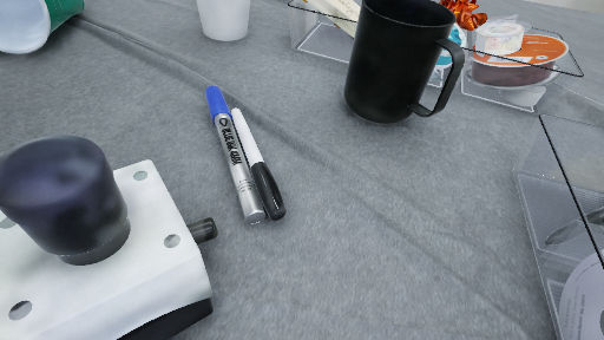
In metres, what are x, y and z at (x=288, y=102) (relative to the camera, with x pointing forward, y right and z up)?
(0.341, -0.015, 0.073)

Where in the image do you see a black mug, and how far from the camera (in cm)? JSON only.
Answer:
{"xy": [388, 52], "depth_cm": 26.7}

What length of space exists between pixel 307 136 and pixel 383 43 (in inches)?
4.09

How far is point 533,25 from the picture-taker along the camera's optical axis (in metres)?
0.595

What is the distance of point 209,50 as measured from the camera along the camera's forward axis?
404 millimetres

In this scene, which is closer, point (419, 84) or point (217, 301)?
point (217, 301)

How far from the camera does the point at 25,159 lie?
0.355 feet

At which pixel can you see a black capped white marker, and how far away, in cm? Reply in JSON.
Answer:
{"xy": [251, 151], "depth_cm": 26.3}

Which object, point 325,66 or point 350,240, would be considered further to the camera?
point 325,66

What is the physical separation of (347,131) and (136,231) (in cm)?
21.8

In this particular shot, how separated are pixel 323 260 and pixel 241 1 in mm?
339

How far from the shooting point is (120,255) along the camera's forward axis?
0.138m

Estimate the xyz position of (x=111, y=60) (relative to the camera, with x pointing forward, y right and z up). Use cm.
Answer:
(36.2, -21.7, 12.4)

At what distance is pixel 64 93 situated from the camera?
1.022ft

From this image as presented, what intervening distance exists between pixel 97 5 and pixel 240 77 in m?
0.285

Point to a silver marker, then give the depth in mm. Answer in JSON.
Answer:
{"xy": [248, 204], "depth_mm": 223}

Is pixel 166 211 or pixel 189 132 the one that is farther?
pixel 189 132

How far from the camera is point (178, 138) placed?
0.283 meters

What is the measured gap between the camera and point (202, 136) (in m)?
0.288

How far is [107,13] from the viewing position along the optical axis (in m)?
0.450
